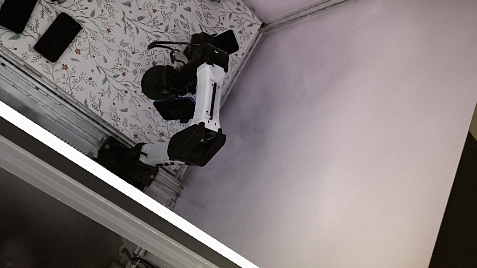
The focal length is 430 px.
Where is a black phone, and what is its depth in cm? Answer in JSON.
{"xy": [62, 35], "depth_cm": 126.7}
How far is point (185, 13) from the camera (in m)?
1.53
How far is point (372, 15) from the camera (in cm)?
129.8
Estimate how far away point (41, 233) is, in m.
1.21
